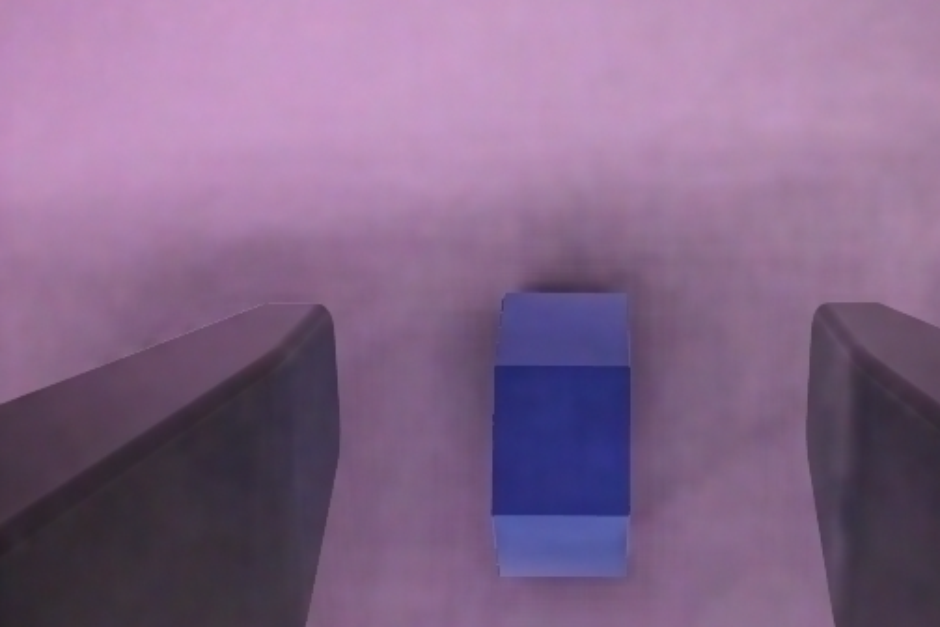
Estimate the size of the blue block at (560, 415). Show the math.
Physical size ≈ 2.1 cm
Endpoints: (560, 292), (560, 576)
Size in the image = 576 - 292 = 284 px
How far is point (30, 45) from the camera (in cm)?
12.0
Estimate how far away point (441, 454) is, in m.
0.116
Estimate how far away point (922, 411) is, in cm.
6.3
